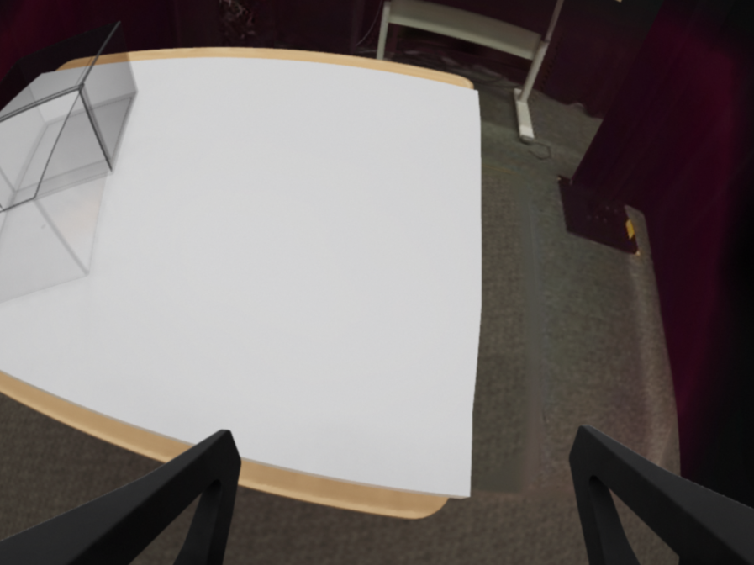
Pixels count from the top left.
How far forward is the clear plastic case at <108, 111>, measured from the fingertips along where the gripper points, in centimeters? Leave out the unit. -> 28.6
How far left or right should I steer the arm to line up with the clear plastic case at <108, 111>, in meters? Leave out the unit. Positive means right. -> -0.304
